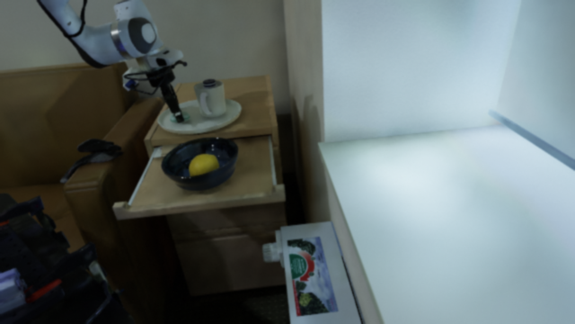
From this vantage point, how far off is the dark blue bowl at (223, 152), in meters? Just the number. 0.947
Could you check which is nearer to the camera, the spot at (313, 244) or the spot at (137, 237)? spot at (313, 244)
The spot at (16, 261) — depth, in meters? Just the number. 0.614
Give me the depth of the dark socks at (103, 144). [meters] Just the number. 1.081
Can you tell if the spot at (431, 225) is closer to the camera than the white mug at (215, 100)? yes
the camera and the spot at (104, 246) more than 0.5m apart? yes
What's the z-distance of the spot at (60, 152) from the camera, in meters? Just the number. 1.436
